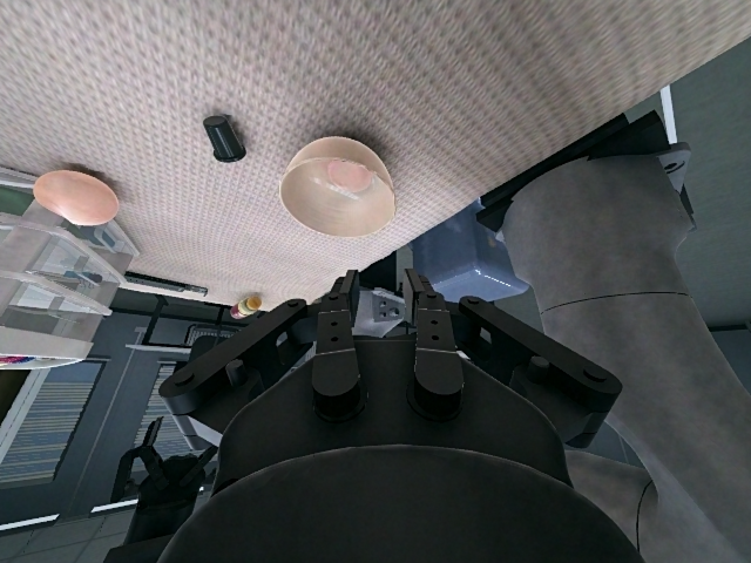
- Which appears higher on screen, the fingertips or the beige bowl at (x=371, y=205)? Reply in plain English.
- The beige bowl at (x=371, y=205) is higher in the picture.
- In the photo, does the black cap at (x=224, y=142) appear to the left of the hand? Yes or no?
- Yes.
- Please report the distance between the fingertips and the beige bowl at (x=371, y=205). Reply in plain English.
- That's about 6.2 inches.
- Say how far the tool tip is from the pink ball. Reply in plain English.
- I'd put it at 14.4 inches.
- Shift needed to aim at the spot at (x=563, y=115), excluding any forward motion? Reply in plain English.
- Translate 6.3 inches right and 4.5 inches up.
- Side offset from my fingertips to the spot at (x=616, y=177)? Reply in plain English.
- That's 8.9 inches right.
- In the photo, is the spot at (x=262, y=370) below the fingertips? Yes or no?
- Yes.
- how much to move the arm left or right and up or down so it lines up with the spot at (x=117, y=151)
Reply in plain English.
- 11.2 inches left and 3.6 inches up, then it's aligned.
